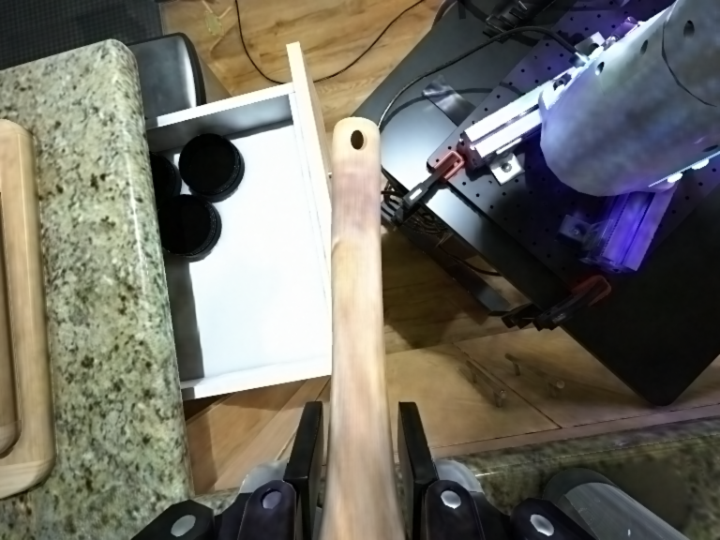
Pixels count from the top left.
What's the distance to the larger wooden cutting board @ <26, 287> from the camera position (centimeters)? No need to be exact. 32
Which of the black lid @ <209, 157> and the spot at pixel <30, 211> is the camera farther from? black lid @ <209, 157>
Where along the depth axis is the spot at pixel <642, 337>, counting from the camera (centimeters)? No need to be exact. 39
Tell me if the cord @ <548, 32> is farther away than the spot at pixel <396, 384>. Yes or no? No
i need the depth for the wooden utensil @ <359, 313>
[centimeters] No need to be exact. 11
camera to the spot at pixel <571, 474> distance pls
[centimeters] No need to be exact. 26
What's the distance from my viewpoint to the spot at pixel <571, 270> (centimeters)? No need to be exact. 39
